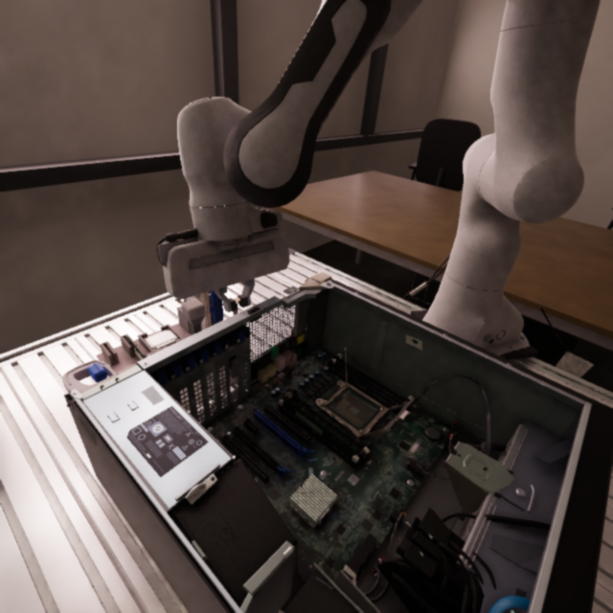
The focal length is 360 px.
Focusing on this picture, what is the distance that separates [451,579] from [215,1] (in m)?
2.302

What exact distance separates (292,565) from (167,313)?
2.012 ft

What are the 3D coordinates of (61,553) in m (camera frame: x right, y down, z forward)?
(-0.271, 0.273, 0.397)

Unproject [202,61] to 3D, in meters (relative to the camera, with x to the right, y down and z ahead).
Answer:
(-0.537, -1.265, 1.849)

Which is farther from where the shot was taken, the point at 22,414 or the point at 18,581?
the point at 22,414

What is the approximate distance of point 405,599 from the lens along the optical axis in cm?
32.4

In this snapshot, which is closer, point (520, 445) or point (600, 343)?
point (520, 445)

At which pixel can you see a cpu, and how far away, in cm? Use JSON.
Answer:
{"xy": [156, 341], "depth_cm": 68.2}

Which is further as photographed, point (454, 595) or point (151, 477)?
point (454, 595)

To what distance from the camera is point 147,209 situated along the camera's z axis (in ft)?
6.383

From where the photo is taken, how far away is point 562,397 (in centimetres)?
42.4

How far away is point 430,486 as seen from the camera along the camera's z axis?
480mm

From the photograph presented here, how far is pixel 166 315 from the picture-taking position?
0.784 metres

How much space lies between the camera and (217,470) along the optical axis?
31.3cm

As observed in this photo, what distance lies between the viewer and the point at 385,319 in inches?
22.56

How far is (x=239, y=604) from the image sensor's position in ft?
0.783

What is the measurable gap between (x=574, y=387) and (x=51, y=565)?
0.854 meters

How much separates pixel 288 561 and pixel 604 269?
5.656 ft
